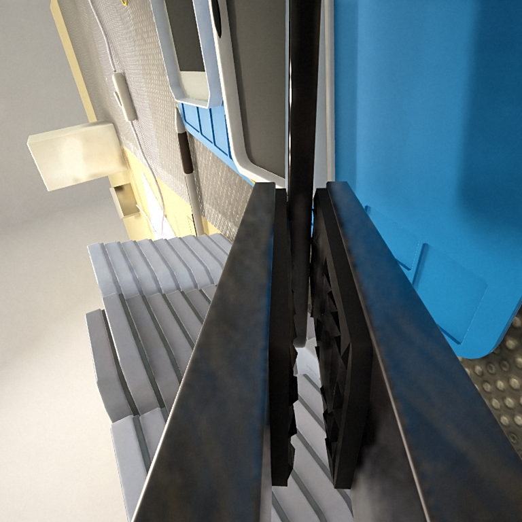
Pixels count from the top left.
please estimate depth for the grey pen
[centimeters]
Answer:
Its depth is about 34.9 centimeters.
Side offset from my fingertips to the grey pen in centimeters?
Answer:
For the grey pen: 9.6 centimeters left.
